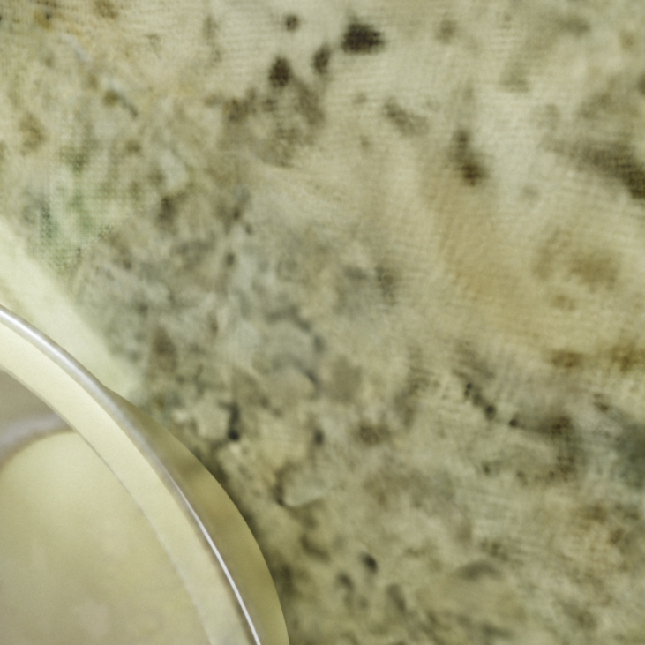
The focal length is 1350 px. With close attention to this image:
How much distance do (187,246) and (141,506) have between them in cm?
6.0

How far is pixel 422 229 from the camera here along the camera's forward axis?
19.6 cm

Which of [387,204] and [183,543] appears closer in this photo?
[183,543]

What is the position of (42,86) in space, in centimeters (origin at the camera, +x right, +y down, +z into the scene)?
(-4.7, -4.0, 22.7)

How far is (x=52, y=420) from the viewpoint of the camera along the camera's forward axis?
0.783ft

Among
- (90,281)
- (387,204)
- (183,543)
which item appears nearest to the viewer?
(183,543)

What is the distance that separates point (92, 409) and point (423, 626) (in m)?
0.069

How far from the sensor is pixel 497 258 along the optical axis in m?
0.190

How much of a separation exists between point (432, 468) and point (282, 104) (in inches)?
2.33

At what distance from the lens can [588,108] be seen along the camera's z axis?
7.07 inches

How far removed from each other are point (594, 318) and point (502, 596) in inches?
1.77

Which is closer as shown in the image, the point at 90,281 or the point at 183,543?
the point at 183,543

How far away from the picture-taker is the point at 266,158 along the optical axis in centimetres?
20.7

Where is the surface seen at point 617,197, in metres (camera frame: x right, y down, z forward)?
(0.039, -0.017, 0.180)

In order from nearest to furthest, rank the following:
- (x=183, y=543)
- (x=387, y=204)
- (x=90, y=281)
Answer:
(x=183, y=543) → (x=387, y=204) → (x=90, y=281)

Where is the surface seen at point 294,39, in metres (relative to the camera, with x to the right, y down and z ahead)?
(-0.004, -0.042, 0.200)

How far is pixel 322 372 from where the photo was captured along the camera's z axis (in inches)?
8.24

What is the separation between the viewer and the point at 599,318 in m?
0.184

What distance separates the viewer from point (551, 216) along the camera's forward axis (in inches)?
7.29

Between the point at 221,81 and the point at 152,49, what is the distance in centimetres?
1.4

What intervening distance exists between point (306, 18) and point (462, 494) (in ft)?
0.242

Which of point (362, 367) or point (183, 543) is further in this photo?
point (362, 367)

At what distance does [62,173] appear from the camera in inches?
9.00
